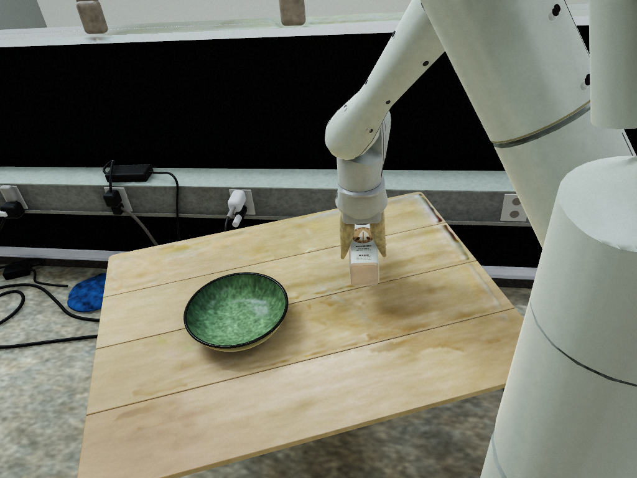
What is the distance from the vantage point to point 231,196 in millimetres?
1441

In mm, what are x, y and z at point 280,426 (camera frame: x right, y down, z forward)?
(-61, 303, 803)

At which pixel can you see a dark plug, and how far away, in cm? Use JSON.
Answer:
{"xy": [13, 212], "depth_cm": 161.3}

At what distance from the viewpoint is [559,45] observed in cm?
43.6

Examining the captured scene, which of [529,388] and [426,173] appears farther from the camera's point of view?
[426,173]

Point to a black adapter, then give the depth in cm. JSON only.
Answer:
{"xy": [12, 272], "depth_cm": 186.8}

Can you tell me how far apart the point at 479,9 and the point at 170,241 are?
1574mm

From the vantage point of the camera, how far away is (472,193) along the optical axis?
1.368 m

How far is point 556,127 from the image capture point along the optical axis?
46.1cm

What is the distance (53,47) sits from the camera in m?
1.438

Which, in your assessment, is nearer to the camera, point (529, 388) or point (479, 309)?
point (529, 388)

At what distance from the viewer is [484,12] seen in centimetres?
43.3

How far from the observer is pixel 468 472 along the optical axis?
117.3 cm

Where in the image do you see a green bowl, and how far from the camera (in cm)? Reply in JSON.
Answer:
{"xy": [236, 309], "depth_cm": 101.3}

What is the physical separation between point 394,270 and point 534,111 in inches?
25.70

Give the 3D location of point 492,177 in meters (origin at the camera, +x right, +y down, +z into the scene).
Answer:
(0.491, -0.175, 1.406)

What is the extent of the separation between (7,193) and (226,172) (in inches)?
28.26

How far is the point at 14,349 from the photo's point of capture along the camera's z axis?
1599 millimetres

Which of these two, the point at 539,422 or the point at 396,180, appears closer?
the point at 539,422

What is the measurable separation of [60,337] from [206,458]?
3.560 feet

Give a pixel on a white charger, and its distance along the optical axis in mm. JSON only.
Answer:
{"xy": [236, 203], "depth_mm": 1420}
